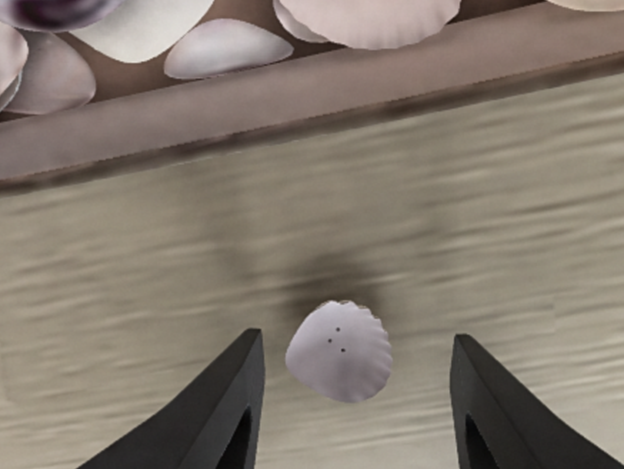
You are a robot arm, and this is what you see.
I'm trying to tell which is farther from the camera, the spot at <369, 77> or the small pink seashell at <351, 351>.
the small pink seashell at <351, 351>
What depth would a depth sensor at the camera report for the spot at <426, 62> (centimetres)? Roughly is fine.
6 centimetres
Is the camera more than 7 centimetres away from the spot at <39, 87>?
yes
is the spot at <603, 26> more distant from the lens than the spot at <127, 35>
no
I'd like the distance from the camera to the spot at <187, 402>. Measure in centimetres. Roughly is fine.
8 centimetres
